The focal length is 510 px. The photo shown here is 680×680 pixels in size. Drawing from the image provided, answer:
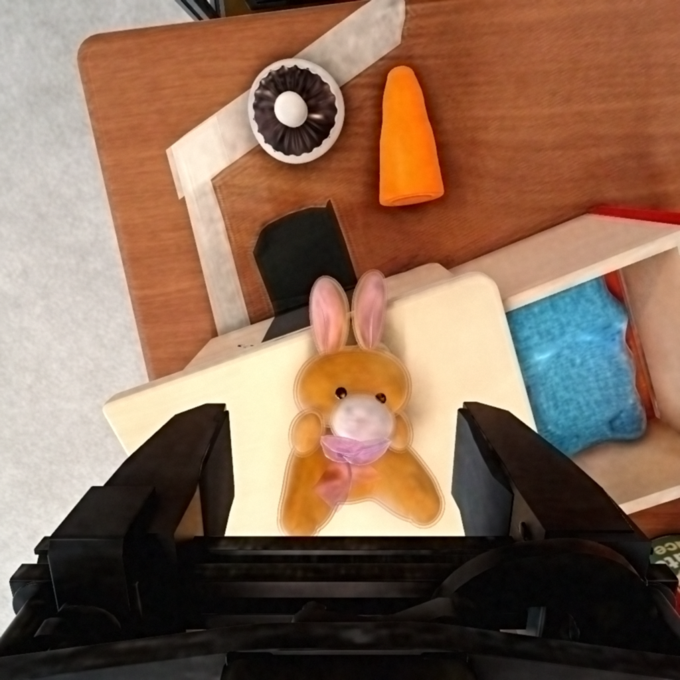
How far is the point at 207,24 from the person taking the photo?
248 millimetres

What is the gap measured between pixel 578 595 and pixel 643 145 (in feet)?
0.862

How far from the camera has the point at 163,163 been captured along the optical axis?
0.872ft

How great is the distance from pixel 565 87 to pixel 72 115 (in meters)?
0.879

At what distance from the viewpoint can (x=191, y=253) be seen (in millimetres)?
279

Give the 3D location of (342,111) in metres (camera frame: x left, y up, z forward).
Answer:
(-0.001, 0.108, 0.241)

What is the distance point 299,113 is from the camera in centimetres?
22.4

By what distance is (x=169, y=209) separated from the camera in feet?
0.894

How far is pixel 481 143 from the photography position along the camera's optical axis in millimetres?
259

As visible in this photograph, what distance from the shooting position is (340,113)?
0.790 feet

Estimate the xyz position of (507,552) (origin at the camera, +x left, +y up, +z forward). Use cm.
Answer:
(-2.2, -2.7, 6.6)

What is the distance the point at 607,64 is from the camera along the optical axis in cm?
24.7

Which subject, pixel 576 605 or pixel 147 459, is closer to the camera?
pixel 576 605

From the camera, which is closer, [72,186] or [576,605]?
[576,605]

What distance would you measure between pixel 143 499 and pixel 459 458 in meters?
0.067

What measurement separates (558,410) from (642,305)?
0.204ft

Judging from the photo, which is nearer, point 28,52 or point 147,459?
point 147,459
